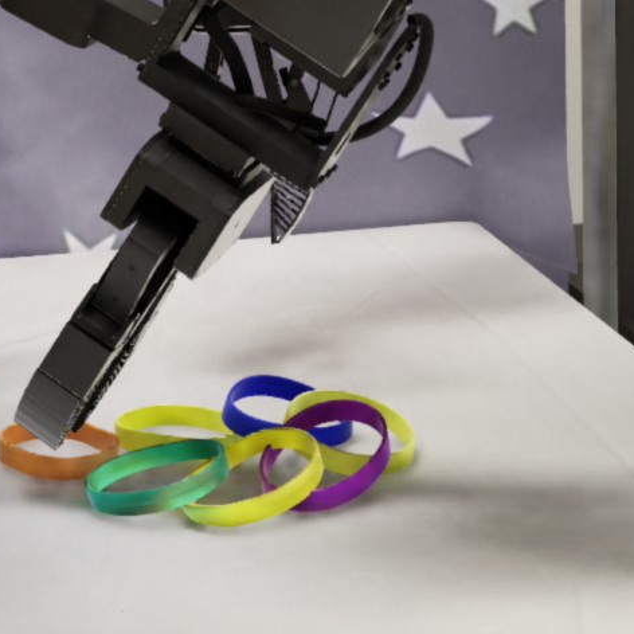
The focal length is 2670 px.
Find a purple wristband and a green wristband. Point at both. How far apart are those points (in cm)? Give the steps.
Purple wristband: at (314, 414), depth ≈ 132.1 cm
Green wristband: at (144, 461), depth ≈ 131.3 cm
Offset across the image ≈ 8.7 cm
Depth offset = 132.1 - 131.3 = 0.8 cm
Straight-line distance = sqrt(offset across the image^2 + depth offset^2) = sqrt(8.7^2 + 0.8^2) = 8.7 cm
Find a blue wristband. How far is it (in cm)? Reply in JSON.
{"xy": [237, 417], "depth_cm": 135.5}
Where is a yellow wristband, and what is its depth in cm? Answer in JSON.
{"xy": [215, 515], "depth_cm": 124.9}
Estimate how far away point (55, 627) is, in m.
1.144
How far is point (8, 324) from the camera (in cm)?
163.3
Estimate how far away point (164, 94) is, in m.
1.251
